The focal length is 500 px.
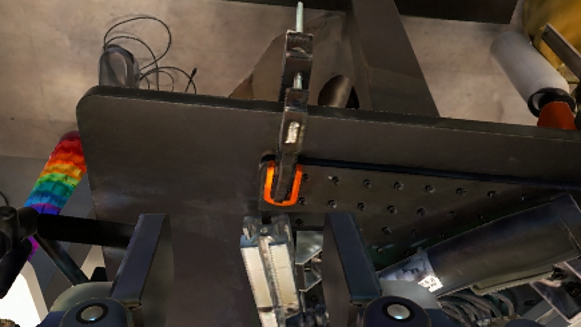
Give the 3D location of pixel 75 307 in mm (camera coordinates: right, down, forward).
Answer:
(-40, 27, 89)

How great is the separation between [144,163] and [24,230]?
157mm

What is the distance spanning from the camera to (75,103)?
3.987ft

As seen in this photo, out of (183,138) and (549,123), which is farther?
(549,123)

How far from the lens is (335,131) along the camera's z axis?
0.405 m

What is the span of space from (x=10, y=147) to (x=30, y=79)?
0.762ft

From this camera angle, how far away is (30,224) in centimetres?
48.4

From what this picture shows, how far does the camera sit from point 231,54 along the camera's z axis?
1.135 metres

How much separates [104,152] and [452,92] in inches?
36.67

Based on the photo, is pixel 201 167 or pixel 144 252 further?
pixel 201 167

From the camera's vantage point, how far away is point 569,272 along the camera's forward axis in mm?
461

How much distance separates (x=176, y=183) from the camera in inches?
17.37

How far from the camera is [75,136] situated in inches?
48.57

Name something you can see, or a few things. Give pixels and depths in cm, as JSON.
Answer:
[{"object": "black cylinder", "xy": [493, 263], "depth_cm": 40.3}]

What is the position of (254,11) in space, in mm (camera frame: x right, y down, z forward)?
(-79, -324, 1080)

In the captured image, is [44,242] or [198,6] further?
[198,6]

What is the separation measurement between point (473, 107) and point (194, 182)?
3.028 ft

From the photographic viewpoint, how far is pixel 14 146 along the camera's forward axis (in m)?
1.292
